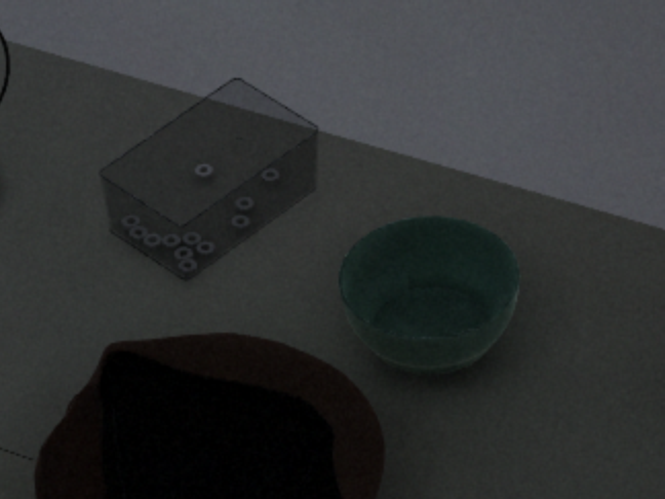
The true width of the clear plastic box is 0.1 meters.
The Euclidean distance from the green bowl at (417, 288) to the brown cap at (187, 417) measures 0.2 meters.
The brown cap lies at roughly 3.8 meters from the camera.
